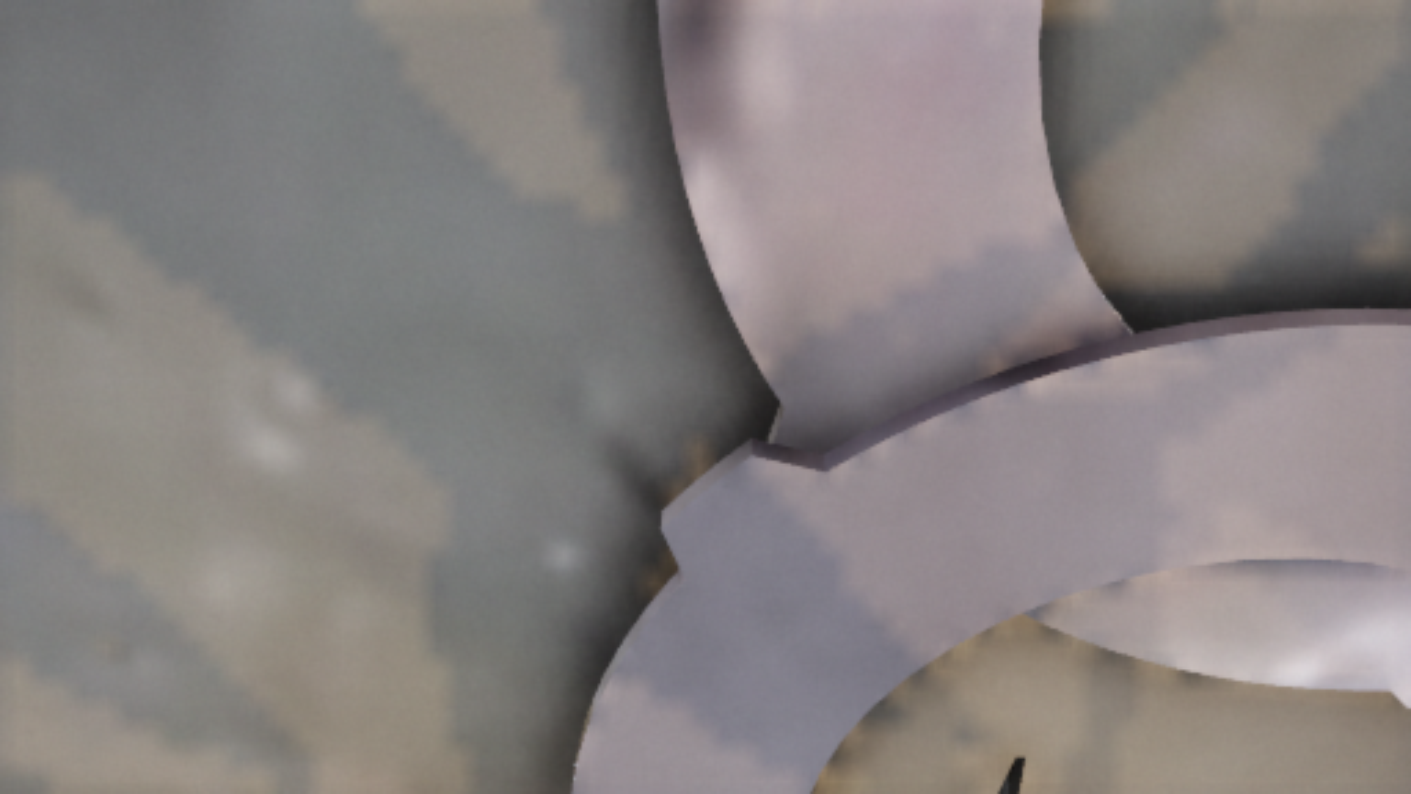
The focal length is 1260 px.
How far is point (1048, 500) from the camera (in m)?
0.080
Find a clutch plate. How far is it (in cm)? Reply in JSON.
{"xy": [930, 232], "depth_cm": 7.2}
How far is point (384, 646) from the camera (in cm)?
9.5
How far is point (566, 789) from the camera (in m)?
0.104
